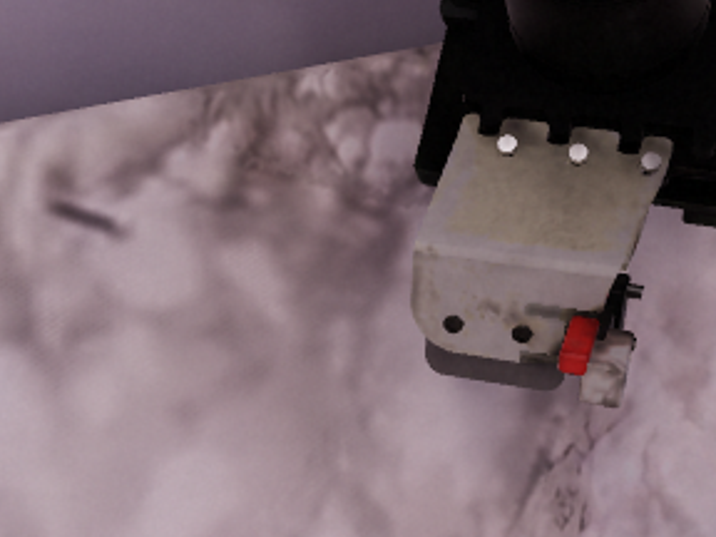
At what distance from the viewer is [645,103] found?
41.4cm

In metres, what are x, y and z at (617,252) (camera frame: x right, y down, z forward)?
(0.068, -0.004, 0.387)

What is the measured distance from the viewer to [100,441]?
19.28 inches

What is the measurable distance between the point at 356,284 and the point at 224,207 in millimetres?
61

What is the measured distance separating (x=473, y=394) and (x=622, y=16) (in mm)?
150

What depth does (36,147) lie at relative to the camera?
0.56m

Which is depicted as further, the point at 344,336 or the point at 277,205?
the point at 277,205

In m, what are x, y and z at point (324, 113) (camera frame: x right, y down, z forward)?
(-0.013, -0.058, 0.554)

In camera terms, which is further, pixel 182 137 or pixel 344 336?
pixel 182 137

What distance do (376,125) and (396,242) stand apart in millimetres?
53

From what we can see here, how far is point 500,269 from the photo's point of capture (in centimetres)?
39.3

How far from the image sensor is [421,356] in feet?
1.61

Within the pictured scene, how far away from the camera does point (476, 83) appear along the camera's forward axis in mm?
427

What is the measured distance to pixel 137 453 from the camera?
48.5 centimetres

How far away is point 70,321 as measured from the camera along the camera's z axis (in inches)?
20.38

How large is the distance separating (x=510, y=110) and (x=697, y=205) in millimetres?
59

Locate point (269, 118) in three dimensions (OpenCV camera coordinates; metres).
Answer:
(-0.033, -0.057, 0.557)

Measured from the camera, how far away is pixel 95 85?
596 millimetres

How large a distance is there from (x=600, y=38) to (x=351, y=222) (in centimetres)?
15.7
